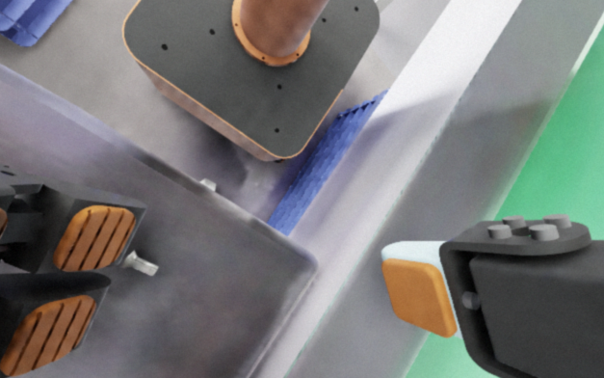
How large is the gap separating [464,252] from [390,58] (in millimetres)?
1163

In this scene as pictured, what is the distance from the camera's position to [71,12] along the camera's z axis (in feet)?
2.197

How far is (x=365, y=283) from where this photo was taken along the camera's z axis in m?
0.105

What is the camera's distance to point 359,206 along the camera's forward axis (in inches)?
5.38

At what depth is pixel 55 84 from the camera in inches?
26.36

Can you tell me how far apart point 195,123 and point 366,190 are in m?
0.790

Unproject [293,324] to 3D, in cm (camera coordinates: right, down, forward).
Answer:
(-0.4, 6.8, 12.0)

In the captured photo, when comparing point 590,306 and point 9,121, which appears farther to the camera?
point 9,121

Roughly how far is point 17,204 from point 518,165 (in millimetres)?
201

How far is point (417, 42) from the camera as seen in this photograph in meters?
1.057

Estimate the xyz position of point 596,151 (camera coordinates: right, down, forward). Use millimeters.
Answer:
(265, -33, 217)

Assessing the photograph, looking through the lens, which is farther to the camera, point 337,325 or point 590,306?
point 337,325

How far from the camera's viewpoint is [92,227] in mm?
61

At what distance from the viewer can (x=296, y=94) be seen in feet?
2.028

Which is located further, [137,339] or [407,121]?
[407,121]

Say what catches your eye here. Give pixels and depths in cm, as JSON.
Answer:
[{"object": "small silver screw", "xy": [134, 261], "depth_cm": 9.1}]

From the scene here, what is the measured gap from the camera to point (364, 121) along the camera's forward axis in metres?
0.663

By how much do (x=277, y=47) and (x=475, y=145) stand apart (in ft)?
1.739
